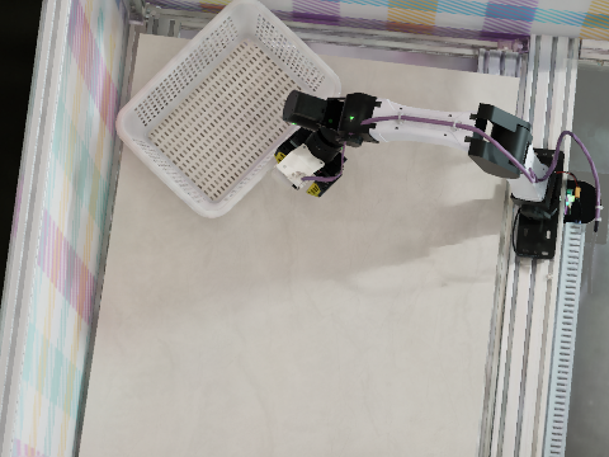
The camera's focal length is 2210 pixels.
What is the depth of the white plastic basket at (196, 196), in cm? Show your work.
Actual size ~ 35.6 cm
Opposite edges: (158, 176), (298, 36)
Size in pixels = sqrt((298 - 158)**2 + (176 - 36)**2) = 198 px
Depth = focal length * actual size / size in pixels = 2210 * 35.6 / 198 = 397.4 cm
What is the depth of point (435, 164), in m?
4.026
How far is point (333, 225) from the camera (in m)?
4.016
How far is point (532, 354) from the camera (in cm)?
395.6
